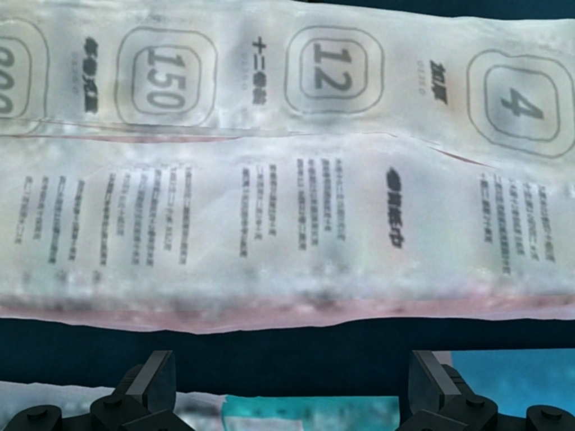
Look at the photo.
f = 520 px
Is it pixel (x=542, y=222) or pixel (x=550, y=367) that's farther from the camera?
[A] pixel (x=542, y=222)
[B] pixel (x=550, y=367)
B
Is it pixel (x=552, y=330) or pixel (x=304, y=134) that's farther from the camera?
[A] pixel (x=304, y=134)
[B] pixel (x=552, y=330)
B
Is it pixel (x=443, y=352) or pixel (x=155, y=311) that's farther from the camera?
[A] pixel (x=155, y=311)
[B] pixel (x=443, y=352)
B
